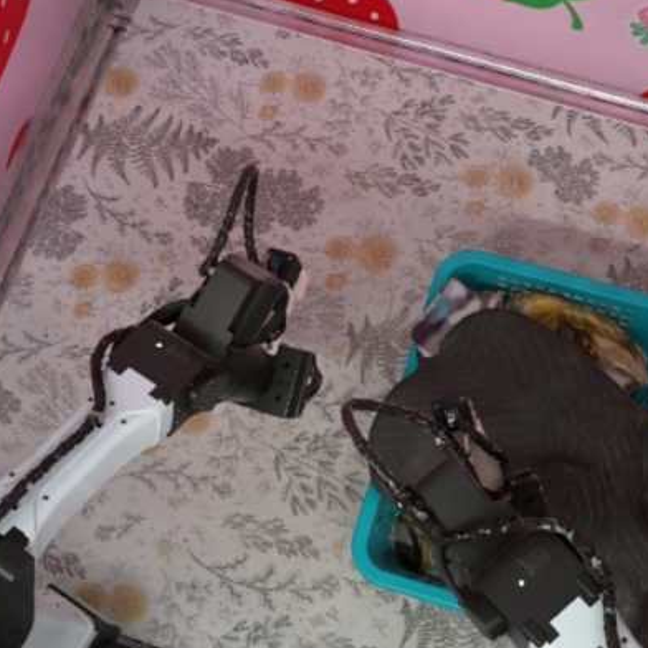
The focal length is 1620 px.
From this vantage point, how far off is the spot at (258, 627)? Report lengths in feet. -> 5.3 feet
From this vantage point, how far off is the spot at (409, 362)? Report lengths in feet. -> 5.2 feet
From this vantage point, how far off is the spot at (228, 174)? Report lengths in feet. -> 5.9 feet
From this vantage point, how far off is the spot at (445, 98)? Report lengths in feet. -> 5.9 feet
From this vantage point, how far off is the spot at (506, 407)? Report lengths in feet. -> 4.9 feet
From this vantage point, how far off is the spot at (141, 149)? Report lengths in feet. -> 6.0 feet
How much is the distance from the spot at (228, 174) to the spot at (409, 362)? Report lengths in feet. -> 1.1 feet
